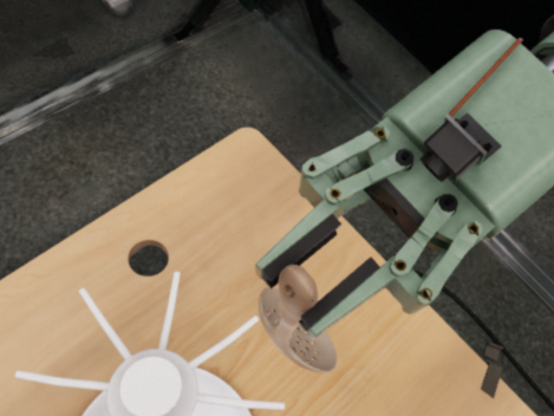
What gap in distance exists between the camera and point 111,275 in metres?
0.681

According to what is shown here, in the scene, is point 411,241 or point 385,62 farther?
point 385,62

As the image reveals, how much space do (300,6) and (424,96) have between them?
1640 mm

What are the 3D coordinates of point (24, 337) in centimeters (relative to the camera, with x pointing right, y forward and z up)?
(-29.2, 63.2, -15.0)

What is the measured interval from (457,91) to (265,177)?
1.604 ft

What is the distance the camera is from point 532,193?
0.963 feet

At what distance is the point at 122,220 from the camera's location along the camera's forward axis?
71.8 cm

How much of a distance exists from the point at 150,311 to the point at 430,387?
36.8 centimetres

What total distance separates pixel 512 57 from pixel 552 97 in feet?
0.111

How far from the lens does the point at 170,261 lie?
0.701 m

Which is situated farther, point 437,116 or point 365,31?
point 365,31

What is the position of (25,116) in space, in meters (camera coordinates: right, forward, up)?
(-0.658, 1.449, 0.239)

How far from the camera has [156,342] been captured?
2.137ft

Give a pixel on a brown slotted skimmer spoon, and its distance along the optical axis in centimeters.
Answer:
[295,281], 25.4 centimeters

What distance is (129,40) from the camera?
1645mm

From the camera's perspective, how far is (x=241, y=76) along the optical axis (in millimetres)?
1651

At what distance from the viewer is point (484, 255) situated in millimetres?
1492

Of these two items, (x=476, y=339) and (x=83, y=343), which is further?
(x=476, y=339)
